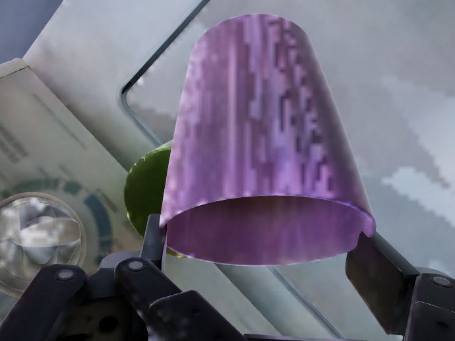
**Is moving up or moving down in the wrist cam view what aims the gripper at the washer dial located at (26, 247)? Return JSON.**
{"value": "down"}

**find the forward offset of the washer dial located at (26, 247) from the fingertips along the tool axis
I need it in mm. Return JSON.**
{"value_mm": 77}

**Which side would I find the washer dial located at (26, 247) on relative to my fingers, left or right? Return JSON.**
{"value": "left"}

